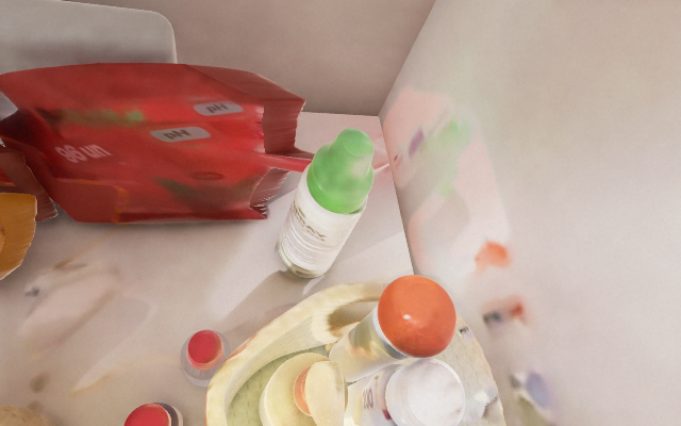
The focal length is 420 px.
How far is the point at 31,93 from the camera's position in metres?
0.26

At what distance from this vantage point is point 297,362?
0.884ft

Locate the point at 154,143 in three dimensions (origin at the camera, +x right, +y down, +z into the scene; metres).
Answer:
(-0.127, -0.048, 0.289)

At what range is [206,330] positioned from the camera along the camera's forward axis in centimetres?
26.2

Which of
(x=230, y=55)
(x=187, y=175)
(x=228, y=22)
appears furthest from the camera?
(x=230, y=55)

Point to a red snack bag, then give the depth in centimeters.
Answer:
(119, 174), 31.8 centimeters

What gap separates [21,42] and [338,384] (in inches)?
11.65

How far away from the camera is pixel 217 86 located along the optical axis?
267mm

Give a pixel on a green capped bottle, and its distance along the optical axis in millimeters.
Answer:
[300,240], 325 millimeters

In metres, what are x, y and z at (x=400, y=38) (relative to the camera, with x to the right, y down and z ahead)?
(0.059, -0.170, 0.414)

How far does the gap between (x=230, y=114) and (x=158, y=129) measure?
1.87 inches

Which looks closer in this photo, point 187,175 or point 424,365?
point 424,365

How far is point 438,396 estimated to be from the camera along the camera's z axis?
0.721ft

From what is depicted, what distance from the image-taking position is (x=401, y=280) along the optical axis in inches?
9.42

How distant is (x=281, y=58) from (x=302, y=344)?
27.0 centimetres

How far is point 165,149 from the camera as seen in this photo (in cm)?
29.7

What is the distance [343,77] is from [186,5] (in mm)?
166

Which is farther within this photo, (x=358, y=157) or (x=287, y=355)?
(x=287, y=355)

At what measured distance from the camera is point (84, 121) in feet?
0.88
